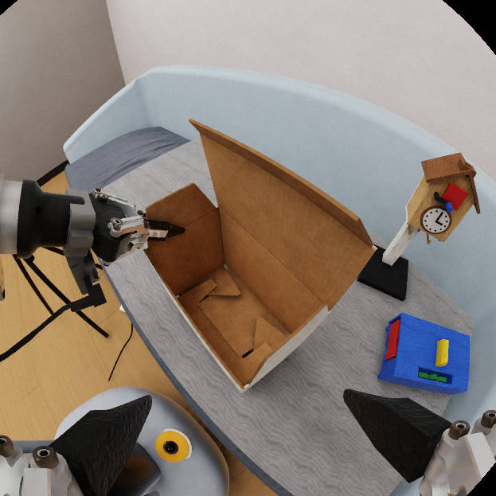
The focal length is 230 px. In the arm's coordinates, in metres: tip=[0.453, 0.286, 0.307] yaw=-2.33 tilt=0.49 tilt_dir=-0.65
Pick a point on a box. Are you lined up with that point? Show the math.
Box: pixel (263, 292)
Spot straight below the gripper: (245, 396)
Gap right in the image ≈ 0.029 m
Gap up in the image ≈ 0.148 m
Image right, in the arm's axes = (cos(yaw), sin(yaw)) = (cos(-2.33), sin(-2.33)) = (-0.688, -0.725)
Image up, in the arm's axes = (-sin(yaw), cos(yaw)) = (0.725, -0.688)
Move = gap right × image right + gap up × image up = 0.029 × (-0.688, -0.725) + 0.148 × (0.725, -0.688) = (0.087, -0.123) m
New position = tip + move = (0.453, 0.286) + (0.087, -0.123) = (0.540, 0.163) m
Distance to move = √(0.087² + (-0.123)²) = 0.151 m
Lined up (within 0.02 m)? 0.151 ≥ 0.02, so no
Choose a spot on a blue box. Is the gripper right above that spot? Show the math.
Blue box: pixel (435, 357)
Spot straight below the gripper: (245, 396)
Gap right in the image ≈ 0.305 m
Gap up in the image ≈ 0.004 m
Image right, in the arm's axes = (cos(yaw), sin(yaw)) = (cos(-2.33), sin(-2.33)) = (-0.688, -0.725)
Image up, in the arm's axes = (-sin(yaw), cos(yaw)) = (0.725, -0.688)
Move = gap right × image right + gap up × image up = 0.305 × (-0.688, -0.725) + 0.004 × (0.725, -0.688) = (-0.207, -0.224) m
New position = tip + move = (0.453, 0.286) + (-0.207, -0.224) = (0.246, 0.062) m
Distance to move = √((-0.207)² + (-0.224)²) = 0.305 m
Lined up (within 0.02 m)? 0.305 ≥ 0.02, so no
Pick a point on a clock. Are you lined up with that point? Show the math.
Clock: pixel (454, 178)
Spot straight below the gripper: (245, 396)
Gap right in the image ≈ 0.261 m
Gap up in the image ≈ 0.174 m
Image right, in the arm's axes = (cos(yaw), sin(yaw)) = (cos(-2.33), sin(-2.33)) = (-0.688, -0.725)
Image up, in the arm's axes = (-sin(yaw), cos(yaw)) = (0.725, -0.688)
Move = gap right × image right + gap up × image up = 0.261 × (-0.688, -0.725) + 0.174 × (0.725, -0.688) = (-0.053, -0.309) m
New position = tip + move = (0.453, 0.286) + (-0.053, -0.309) = (0.400, -0.023) m
Distance to move = √((-0.053)² + (-0.309)²) = 0.314 m
Lined up (within 0.02 m)? 0.314 ≥ 0.02, so no
